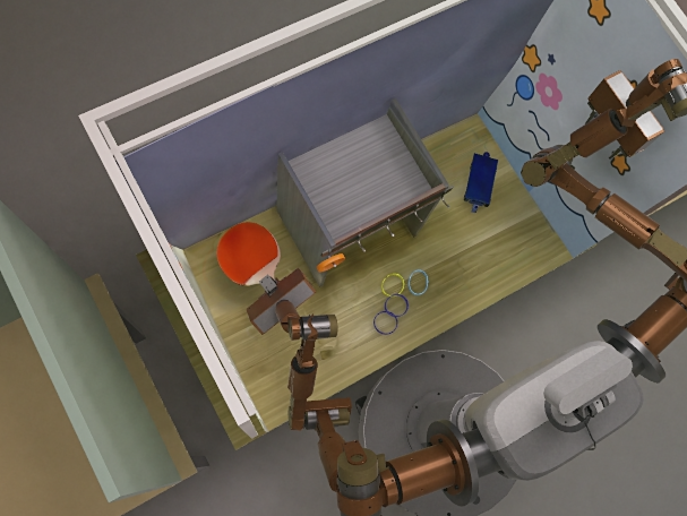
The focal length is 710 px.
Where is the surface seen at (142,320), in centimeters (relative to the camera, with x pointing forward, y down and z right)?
(265.2, 23.4, -75.1)

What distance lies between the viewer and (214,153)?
142.3 centimetres

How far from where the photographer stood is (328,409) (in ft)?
5.509

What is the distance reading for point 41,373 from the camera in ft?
6.091

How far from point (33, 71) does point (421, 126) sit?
1746 millimetres

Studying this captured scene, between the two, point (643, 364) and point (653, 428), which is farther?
point (653, 428)

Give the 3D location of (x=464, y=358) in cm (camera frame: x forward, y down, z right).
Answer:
(238.8, 33.7, 40.8)

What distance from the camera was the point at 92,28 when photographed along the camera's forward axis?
2.955m

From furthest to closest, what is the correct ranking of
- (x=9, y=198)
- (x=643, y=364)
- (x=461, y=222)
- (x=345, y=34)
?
(x=345, y=34) > (x=9, y=198) > (x=461, y=222) > (x=643, y=364)

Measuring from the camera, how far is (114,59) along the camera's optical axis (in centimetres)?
292.7

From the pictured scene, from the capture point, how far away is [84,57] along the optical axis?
9.569 feet

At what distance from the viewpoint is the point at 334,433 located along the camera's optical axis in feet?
5.195

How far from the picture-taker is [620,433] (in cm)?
271.3

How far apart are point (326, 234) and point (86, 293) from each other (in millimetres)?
681

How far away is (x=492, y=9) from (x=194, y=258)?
102.1 cm

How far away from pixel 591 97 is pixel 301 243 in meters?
0.827

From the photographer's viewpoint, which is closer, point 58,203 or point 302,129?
point 302,129
